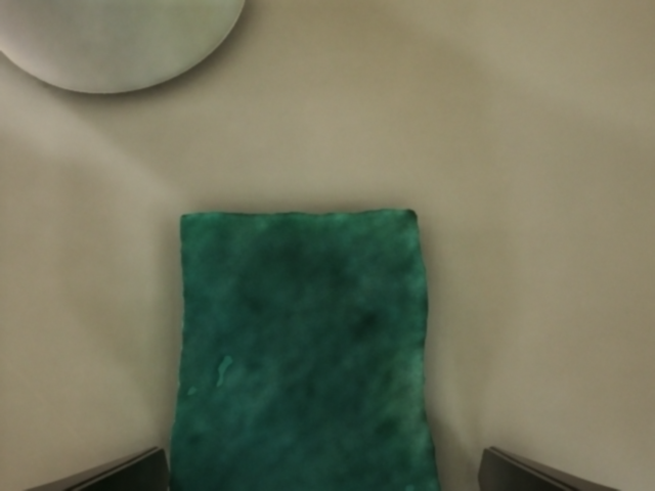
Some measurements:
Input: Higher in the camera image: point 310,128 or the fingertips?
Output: point 310,128
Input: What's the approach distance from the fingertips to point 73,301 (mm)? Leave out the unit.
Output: 36
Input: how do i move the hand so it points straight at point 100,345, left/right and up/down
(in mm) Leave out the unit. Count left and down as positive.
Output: [61, -13]
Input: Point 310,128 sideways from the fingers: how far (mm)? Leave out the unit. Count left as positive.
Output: 4
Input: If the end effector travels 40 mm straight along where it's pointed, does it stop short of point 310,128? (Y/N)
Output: Y
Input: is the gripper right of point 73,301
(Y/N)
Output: Y
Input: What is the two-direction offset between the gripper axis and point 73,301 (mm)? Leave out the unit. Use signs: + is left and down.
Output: [70, -21]
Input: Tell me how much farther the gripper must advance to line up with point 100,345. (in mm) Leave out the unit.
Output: 27
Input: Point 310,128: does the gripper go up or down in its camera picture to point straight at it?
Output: up
